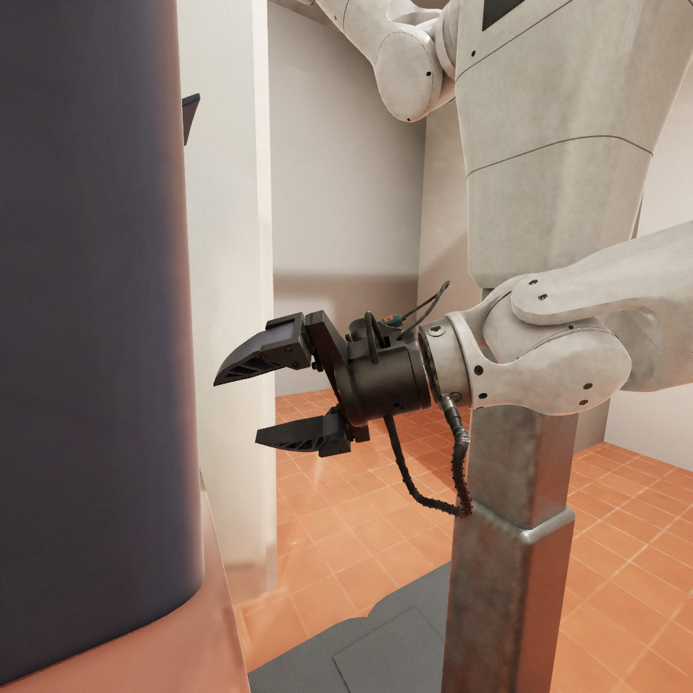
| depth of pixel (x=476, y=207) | 0.417 m |
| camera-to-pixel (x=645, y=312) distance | 0.216 m |
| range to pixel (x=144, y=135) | 0.114 m |
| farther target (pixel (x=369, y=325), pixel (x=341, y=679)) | pixel (x=341, y=679) |
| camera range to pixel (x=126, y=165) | 0.112 m |
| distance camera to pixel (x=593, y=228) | 0.336 m |
